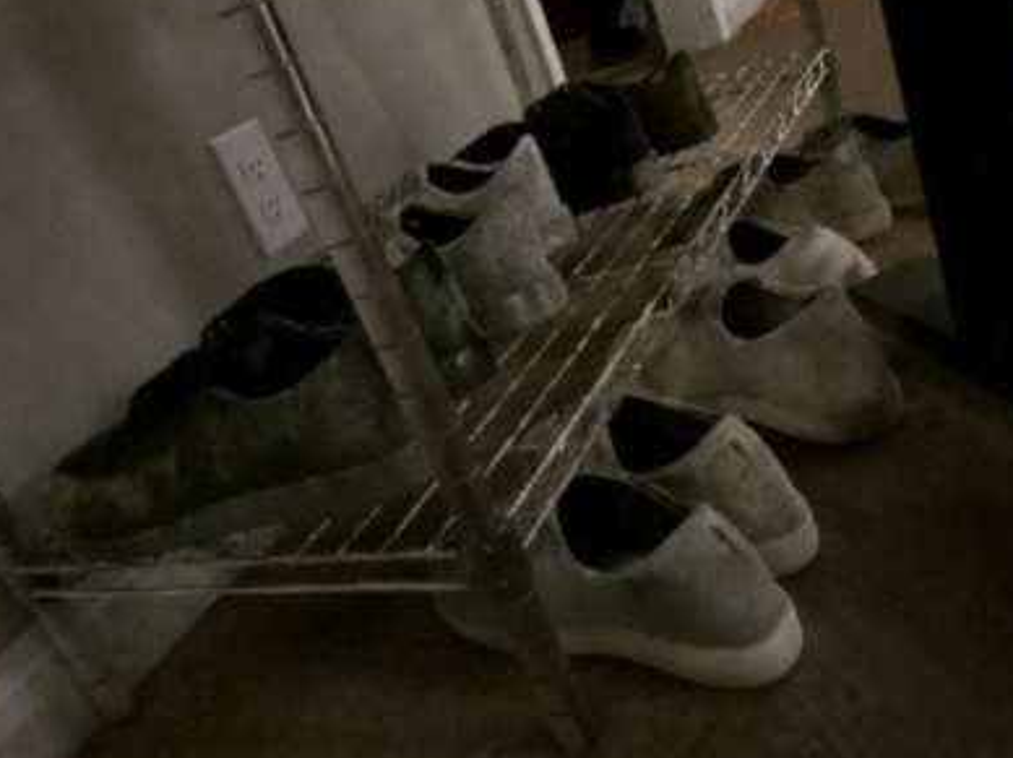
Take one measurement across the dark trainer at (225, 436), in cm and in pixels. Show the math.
Physical size ≈ 11.6 cm
Edges: (204, 341), (246, 531)
Size in pixels = √((246 - 204)² + (531 - 341)²) = 195 px
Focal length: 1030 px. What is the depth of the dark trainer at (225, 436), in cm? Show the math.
Distance = focal length · physical size / size in pixels = 1030 · 11.6 / 195 = 61.3 cm
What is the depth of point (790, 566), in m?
0.62
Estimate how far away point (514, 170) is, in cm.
84.1
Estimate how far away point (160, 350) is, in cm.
85.9
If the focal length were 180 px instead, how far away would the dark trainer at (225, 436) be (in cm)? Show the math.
Distance = focal length · physical size / size in pixels = 180 · 11.6 / 195 = 10.7 cm
